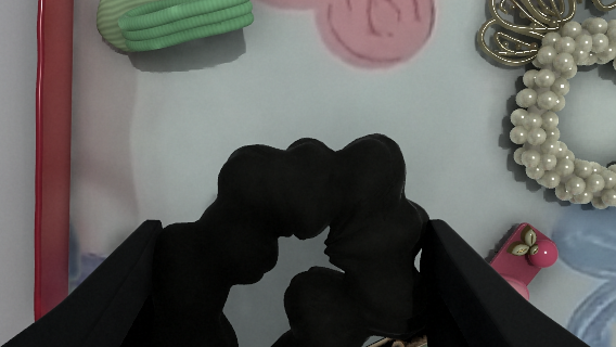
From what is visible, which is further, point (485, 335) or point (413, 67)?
point (413, 67)

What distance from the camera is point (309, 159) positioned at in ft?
0.381

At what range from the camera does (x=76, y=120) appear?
203 mm

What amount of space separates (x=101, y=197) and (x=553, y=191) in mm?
154

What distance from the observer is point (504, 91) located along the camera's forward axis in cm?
20.4

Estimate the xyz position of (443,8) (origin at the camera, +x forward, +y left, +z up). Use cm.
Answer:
(19.7, -4.3, 5.3)

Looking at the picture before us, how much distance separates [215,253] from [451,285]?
0.043m

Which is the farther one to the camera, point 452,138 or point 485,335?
point 452,138

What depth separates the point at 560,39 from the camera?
0.623ft

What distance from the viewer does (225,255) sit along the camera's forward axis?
0.112 meters

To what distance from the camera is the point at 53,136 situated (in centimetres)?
18.3

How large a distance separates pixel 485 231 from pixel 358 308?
108 mm

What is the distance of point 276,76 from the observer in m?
0.202

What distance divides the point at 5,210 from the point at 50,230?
3.1 cm

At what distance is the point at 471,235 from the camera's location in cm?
21.4

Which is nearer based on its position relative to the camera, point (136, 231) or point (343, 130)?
point (136, 231)

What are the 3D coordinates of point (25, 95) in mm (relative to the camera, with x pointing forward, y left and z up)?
(200, 93, 26)
